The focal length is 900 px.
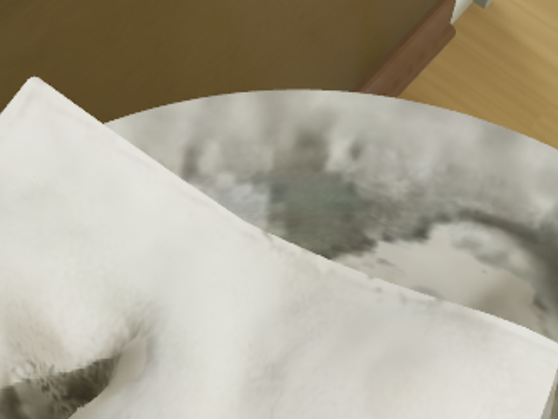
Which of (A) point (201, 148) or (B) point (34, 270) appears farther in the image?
(A) point (201, 148)

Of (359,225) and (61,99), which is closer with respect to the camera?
(61,99)

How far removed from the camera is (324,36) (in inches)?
40.49

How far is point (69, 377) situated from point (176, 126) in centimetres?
8.8

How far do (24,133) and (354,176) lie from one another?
10.2 cm

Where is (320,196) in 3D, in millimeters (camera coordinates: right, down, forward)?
(12, -4, 261)

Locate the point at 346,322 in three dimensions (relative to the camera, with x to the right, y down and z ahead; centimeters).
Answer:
(1.4, 2.3, 18.6)

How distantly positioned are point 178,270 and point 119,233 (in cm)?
1.5

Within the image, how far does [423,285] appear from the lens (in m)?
0.287

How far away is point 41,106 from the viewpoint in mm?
185

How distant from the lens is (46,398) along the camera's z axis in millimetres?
188

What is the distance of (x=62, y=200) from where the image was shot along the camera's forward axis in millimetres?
185

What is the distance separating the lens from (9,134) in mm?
182

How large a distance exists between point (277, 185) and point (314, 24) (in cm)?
75.3

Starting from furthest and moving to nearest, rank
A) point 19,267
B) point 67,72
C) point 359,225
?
point 67,72 → point 359,225 → point 19,267

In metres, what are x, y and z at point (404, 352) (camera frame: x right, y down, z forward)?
(0.025, 0.028, 0.178)

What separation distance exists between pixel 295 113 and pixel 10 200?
0.095 metres

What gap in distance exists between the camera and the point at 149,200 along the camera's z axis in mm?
193

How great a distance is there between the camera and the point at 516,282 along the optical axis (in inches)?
10.35

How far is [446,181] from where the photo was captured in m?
0.246

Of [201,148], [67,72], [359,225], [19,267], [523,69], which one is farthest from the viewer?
[523,69]

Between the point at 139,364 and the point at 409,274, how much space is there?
13.4 cm
